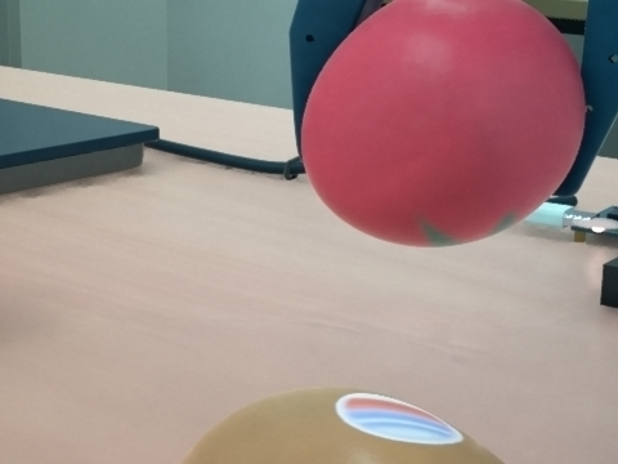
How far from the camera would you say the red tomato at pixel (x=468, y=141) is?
21.8 centimeters
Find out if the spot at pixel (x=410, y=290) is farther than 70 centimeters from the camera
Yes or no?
no
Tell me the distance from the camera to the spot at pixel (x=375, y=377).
35.1 centimeters
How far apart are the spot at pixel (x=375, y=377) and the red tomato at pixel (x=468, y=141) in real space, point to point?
14.3 centimeters
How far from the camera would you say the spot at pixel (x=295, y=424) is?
17.8 centimeters
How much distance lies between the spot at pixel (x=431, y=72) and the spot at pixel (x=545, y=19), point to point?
2.9 centimeters
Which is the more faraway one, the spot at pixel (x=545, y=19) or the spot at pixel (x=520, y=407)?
the spot at pixel (x=520, y=407)
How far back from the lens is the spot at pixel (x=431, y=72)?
21.7 centimeters
